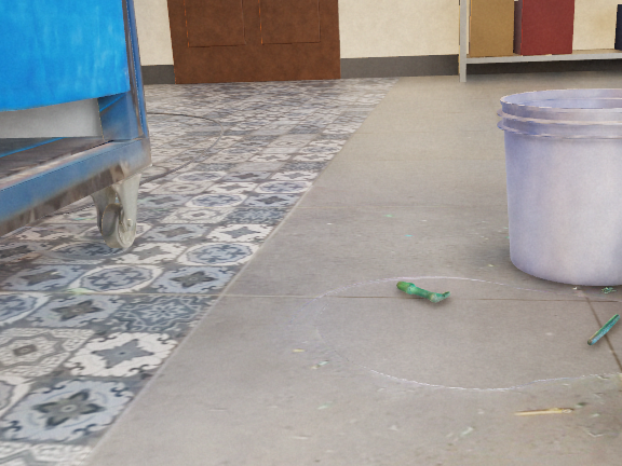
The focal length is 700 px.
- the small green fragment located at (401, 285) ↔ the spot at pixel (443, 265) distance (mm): 104
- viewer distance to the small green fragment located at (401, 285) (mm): 781
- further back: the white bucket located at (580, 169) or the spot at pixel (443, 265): spot at pixel (443, 265)
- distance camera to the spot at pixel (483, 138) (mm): 1751
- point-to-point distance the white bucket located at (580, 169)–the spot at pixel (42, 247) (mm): 741
